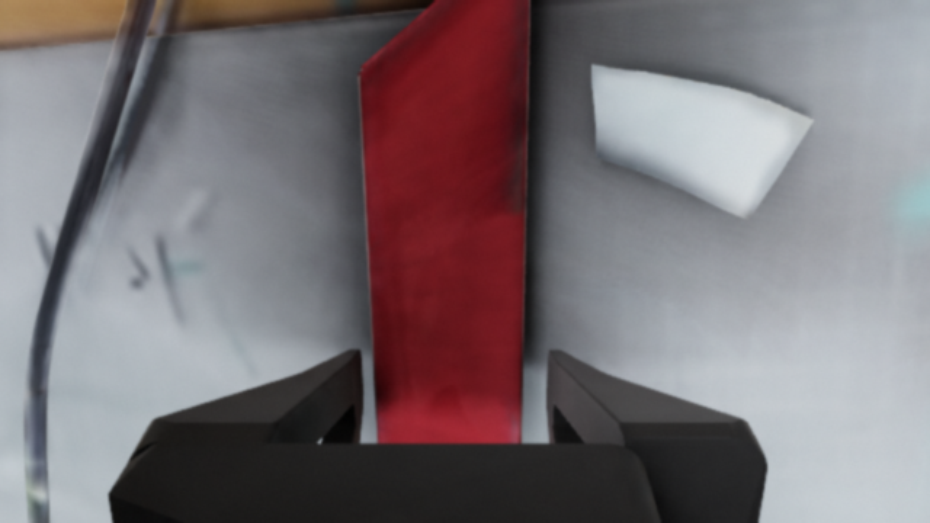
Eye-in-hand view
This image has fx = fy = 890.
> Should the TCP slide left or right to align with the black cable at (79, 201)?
Left.
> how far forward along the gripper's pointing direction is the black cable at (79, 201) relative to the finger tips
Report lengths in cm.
About 1.2 cm.
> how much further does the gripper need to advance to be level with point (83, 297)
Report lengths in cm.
About 1.7 cm.
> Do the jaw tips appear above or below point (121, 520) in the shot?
Above.
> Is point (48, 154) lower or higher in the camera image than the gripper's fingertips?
Higher.
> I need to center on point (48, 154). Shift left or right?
Left.
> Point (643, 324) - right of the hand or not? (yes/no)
Yes.
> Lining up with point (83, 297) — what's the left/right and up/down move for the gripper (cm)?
8.9 cm to the left; 1.2 cm up.
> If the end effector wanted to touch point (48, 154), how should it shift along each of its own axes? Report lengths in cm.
9.1 cm to the left; 4.7 cm up; 1.6 cm forward.
